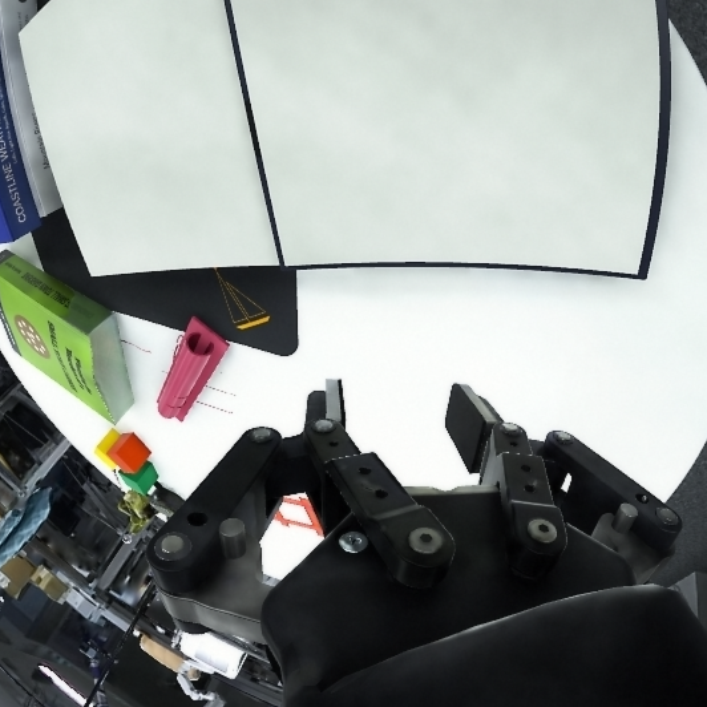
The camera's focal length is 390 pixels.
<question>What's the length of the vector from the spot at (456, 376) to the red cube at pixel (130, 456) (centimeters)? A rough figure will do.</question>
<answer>53cm</answer>
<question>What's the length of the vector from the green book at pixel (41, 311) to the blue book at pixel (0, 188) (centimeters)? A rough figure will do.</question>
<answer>18cm</answer>
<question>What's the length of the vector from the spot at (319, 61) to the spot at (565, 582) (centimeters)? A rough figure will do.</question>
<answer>21cm</answer>
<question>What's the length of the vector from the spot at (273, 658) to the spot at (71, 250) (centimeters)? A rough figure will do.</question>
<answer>45cm</answer>
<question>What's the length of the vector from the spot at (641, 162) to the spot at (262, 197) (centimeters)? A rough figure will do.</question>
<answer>19cm</answer>
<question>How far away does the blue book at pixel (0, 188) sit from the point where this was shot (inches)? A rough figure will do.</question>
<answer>9in</answer>
